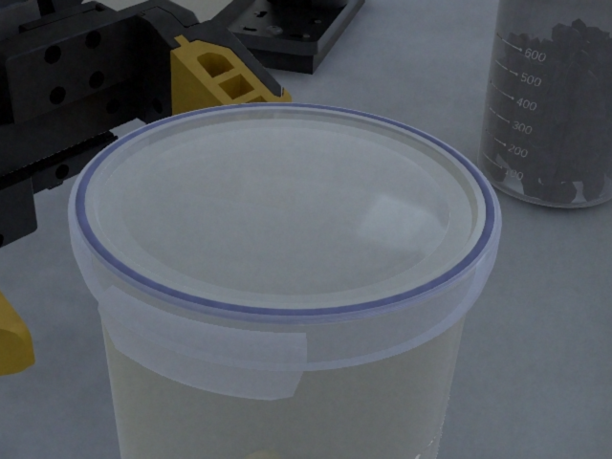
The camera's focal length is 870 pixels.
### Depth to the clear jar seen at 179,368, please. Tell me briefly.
The range from the camera to the clear jar seen at 179,368 is 16.8 cm.

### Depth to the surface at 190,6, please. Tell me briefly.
The range from the camera to the surface at 190,6 is 150.2 cm.

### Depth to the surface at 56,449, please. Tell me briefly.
The range from the camera to the surface at 56,449 is 32.0 cm.

